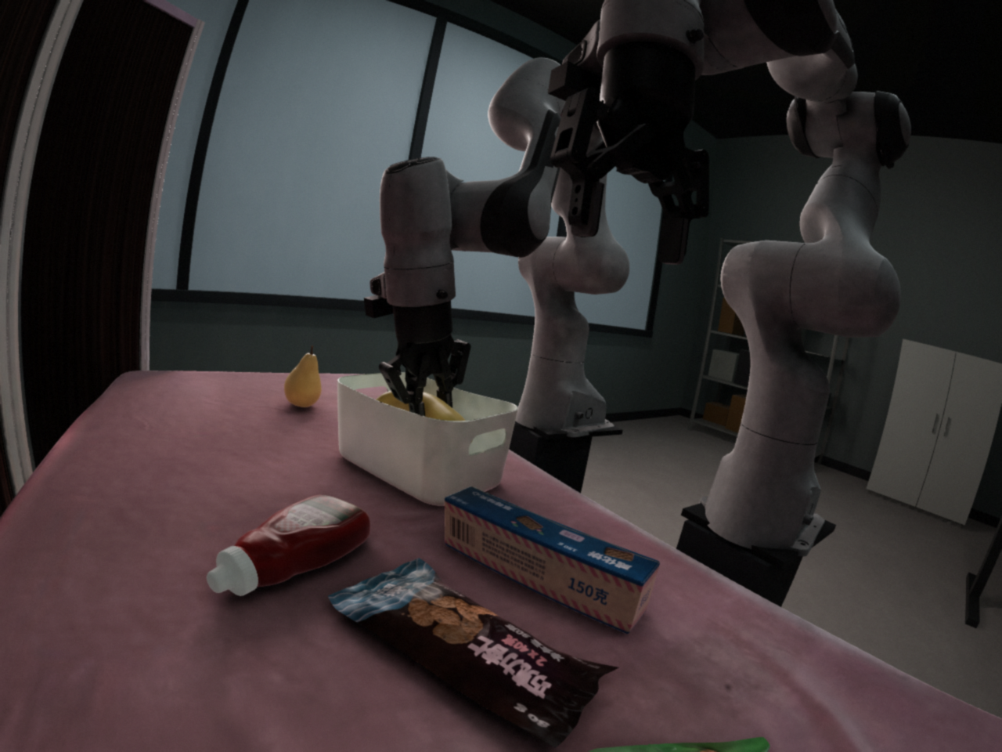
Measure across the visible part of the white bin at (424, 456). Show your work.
True size ≈ 23.5 cm
Edges: (338, 423), (506, 460)
Size in the image = √((506 − 338)² + (460 − 423)²) = 172 px
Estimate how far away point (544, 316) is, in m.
0.903
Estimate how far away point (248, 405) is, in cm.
79.1
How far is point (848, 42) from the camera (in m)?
0.308
